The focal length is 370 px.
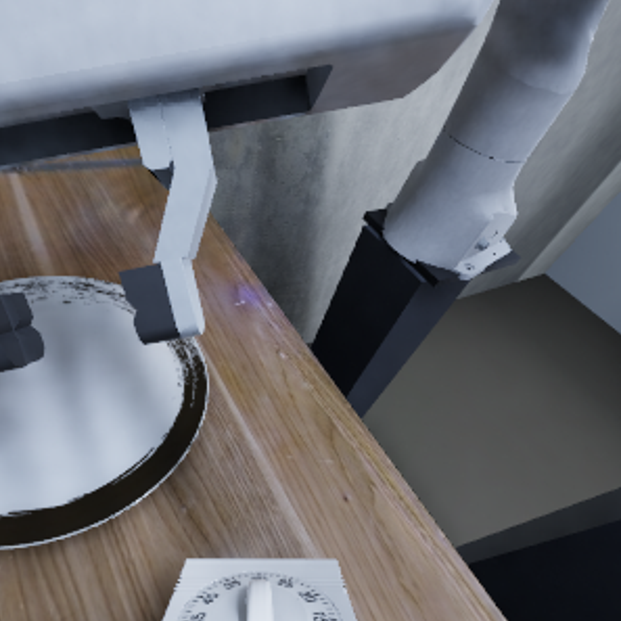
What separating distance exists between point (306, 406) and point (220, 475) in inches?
4.32

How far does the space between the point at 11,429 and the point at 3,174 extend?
0.39 m

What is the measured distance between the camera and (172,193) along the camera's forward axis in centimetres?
8.1

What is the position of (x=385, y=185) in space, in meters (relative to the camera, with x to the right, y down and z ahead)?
(0.206, -0.328, 1.294)

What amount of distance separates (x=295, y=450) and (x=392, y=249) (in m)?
0.39

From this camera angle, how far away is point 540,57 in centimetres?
47.0

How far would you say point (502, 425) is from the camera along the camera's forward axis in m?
1.61

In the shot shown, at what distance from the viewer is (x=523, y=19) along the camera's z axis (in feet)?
1.59

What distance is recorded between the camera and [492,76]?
488mm

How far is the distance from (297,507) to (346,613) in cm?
15.1

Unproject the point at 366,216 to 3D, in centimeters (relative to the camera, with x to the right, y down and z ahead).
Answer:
(7.7, -12.2, 64.8)

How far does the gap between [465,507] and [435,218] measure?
1155 millimetres

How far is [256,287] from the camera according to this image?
1.494ft

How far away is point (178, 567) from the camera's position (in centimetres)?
20.7

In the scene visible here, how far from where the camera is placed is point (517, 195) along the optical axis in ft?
5.95

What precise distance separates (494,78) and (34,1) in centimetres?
50.6

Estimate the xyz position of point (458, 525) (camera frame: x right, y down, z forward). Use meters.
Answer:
(0.508, 0.777, 1.189)

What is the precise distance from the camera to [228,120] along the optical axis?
10.3 centimetres
